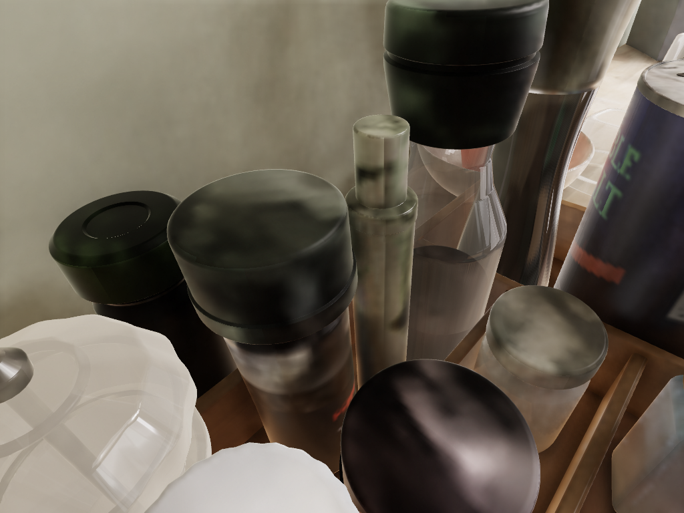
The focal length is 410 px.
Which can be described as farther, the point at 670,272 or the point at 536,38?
the point at 670,272

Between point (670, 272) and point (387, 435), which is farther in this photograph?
point (670, 272)

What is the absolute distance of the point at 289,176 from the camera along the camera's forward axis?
130 mm

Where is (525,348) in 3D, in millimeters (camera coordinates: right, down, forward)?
(71, 35, 159)

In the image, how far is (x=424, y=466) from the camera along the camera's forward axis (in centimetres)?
10.0

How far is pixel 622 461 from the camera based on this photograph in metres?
0.172

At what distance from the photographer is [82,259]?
5.50 inches

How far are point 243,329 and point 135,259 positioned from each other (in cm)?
5.7

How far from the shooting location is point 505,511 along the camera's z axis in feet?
0.303

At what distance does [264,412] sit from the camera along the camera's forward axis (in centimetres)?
15.6

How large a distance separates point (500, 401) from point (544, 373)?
0.162ft

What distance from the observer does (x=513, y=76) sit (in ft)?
0.415

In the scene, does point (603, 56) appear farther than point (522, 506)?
Yes

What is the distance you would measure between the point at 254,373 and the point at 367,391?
0.134 feet

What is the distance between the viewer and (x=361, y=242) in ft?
0.447

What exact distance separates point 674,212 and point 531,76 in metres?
0.081

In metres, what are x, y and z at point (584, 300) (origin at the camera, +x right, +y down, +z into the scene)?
(0.122, 0.022, 0.208)
